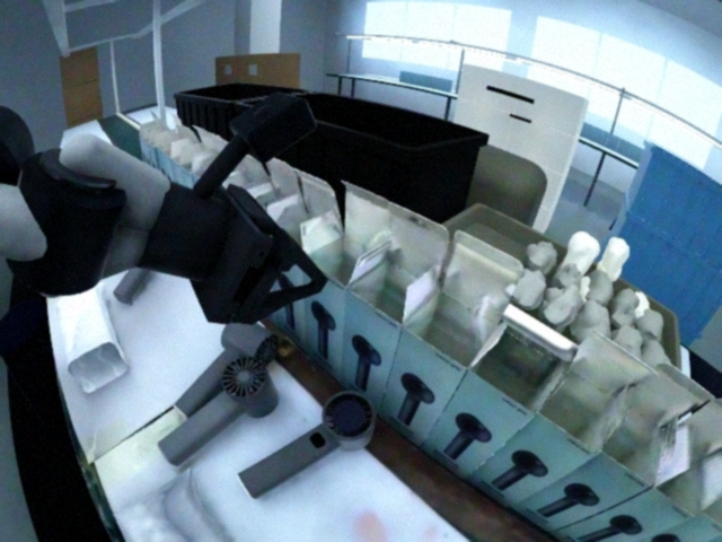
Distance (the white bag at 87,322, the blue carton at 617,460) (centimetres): 69.5
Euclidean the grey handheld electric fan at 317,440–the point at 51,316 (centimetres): 56.3
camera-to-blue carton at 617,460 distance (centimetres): 23.3
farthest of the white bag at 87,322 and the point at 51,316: point at 51,316
